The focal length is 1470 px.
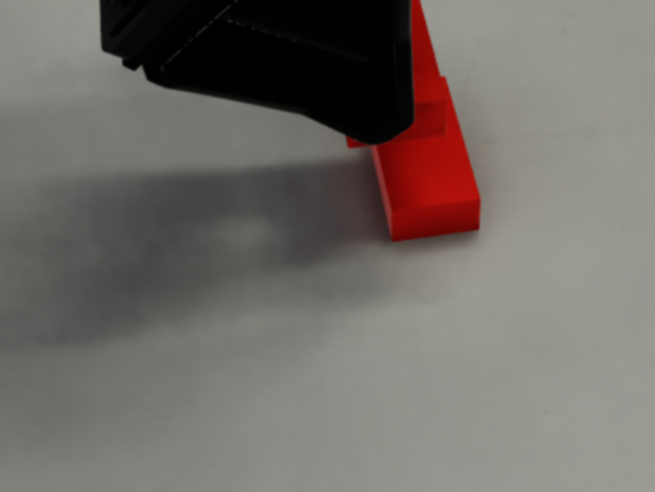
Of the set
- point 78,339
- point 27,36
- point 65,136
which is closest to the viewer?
point 78,339

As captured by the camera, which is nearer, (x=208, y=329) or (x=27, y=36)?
(x=208, y=329)

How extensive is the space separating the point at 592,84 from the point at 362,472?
15.4cm

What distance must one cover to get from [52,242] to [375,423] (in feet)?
0.362

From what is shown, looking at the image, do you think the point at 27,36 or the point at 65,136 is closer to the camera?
the point at 65,136

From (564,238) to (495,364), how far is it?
4.8 centimetres

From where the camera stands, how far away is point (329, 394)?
0.377m

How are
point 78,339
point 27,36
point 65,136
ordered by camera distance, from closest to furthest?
1. point 78,339
2. point 65,136
3. point 27,36

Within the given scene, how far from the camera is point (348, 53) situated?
337 millimetres

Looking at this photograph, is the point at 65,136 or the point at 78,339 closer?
the point at 78,339

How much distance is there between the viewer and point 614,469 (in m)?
0.358

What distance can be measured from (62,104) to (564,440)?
19.0cm

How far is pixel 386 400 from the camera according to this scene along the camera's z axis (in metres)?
0.375

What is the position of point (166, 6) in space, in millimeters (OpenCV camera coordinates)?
(-33, -48, 299)

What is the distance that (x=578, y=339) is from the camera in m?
0.385

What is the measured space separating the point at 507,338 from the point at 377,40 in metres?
0.092

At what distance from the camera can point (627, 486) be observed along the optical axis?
355 millimetres

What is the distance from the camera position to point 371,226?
415 millimetres

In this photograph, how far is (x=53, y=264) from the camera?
1.349ft

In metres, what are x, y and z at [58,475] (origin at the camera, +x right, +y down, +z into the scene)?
(-0.067, 0.057, 0.366)

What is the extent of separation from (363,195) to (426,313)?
4.7 centimetres

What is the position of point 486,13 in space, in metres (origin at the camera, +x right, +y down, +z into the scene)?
(0.051, -0.074, 0.472)

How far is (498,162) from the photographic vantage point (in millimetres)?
428
